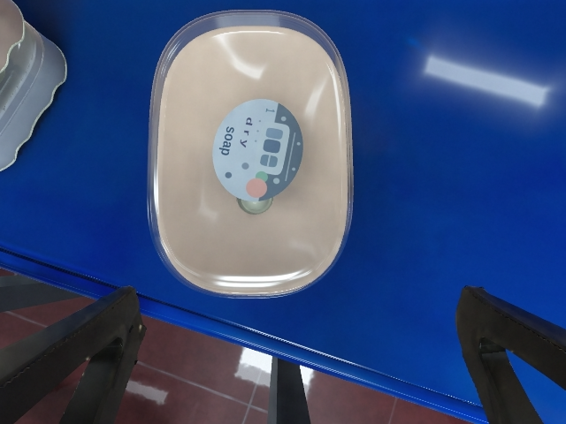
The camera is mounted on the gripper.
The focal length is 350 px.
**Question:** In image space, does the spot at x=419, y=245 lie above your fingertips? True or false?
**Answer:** True

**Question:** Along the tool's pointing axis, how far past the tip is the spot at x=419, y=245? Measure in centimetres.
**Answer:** 17.0 centimetres

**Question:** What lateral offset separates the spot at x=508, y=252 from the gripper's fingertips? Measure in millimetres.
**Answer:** 187 millimetres to the right

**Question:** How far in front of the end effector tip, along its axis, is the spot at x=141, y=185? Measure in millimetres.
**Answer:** 198 millimetres

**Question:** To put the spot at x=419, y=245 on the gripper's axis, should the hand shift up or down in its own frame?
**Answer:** Down

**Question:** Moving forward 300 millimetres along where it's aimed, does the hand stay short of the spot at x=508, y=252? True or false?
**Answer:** False

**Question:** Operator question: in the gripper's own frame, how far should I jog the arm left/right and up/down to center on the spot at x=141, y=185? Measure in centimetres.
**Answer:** 12.6 centimetres to the left and 4.8 centimetres down

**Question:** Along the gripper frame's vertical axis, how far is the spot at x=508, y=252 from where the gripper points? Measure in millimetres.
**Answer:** 96 millimetres down

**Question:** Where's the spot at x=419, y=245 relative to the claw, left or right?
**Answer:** Right

